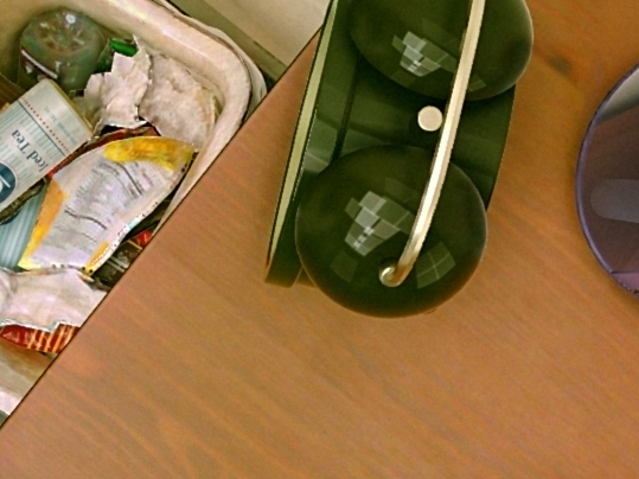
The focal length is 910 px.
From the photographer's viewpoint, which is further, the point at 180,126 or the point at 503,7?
the point at 180,126

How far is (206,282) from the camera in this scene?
32.6cm

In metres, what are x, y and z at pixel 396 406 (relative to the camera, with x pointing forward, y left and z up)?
(0.326, -0.027, -0.059)

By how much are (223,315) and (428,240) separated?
4.96 inches

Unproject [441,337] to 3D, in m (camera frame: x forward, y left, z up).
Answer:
(0.327, -0.043, -0.035)

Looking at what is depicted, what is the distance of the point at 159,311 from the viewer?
1.069 feet

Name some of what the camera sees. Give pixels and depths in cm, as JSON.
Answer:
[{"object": "can", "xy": [21, 153], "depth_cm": 66.2}, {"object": "tissue", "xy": [104, 102], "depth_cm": 72.4}]

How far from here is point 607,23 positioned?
33.3 cm

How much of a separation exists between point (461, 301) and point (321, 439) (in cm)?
7.0

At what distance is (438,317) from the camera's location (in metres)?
0.327

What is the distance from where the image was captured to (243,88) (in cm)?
69.1

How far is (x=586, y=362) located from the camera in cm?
32.7

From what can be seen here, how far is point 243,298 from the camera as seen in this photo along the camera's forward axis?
1.071ft

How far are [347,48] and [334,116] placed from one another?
0.018 m

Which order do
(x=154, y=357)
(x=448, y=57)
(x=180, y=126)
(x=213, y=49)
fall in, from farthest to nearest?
(x=180, y=126) > (x=213, y=49) > (x=154, y=357) > (x=448, y=57)

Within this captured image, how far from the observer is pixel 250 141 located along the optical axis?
12.96 inches

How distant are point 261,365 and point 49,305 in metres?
0.422

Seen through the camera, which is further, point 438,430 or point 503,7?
point 438,430
